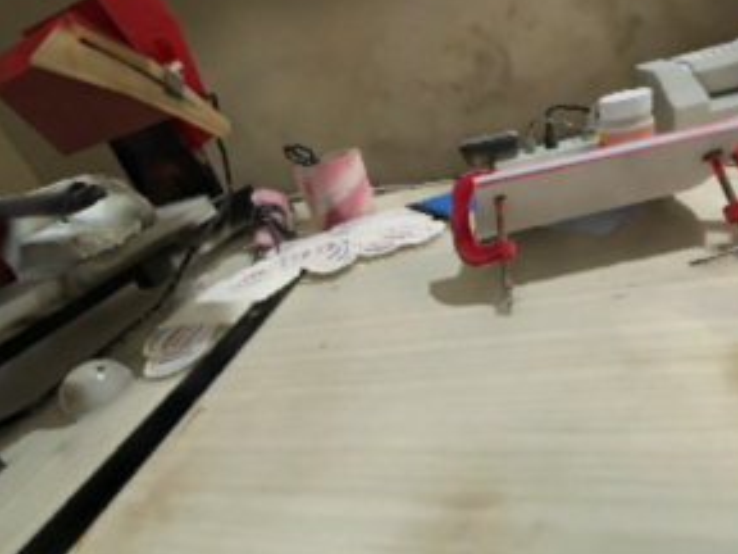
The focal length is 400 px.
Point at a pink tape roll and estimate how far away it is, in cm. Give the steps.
Pixel: (349, 170)
Opposite edges: (300, 187), (363, 162)
Span in the image = sqrt((363 - 300)**2 + (187 - 162)**2) = 68 px
Physical span ~ 11.3 cm
Depth = focal length * physical span / span in the image = 400 * 11.3 / 68 = 66.5 cm
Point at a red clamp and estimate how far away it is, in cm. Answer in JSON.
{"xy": [459, 221], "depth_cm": 36.3}
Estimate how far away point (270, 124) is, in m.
0.907
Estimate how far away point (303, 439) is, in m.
0.273
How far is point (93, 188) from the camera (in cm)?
29.5
